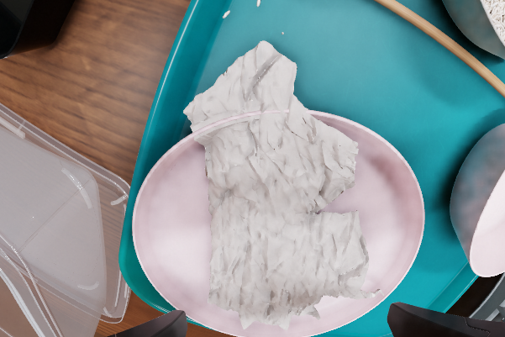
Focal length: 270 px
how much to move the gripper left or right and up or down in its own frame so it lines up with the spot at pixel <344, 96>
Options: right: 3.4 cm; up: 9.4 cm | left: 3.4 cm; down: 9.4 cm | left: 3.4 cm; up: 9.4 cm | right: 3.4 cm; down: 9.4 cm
right: 3.4 cm; up: 9.4 cm
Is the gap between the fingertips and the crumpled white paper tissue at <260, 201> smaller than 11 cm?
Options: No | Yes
Yes
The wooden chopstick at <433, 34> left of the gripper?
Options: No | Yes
No
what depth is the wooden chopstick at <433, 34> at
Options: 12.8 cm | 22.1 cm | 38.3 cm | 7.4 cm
12.8 cm
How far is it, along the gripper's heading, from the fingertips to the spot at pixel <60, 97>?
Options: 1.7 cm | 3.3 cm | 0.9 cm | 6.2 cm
6.2 cm
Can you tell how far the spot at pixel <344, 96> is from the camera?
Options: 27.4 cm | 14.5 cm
14.5 cm
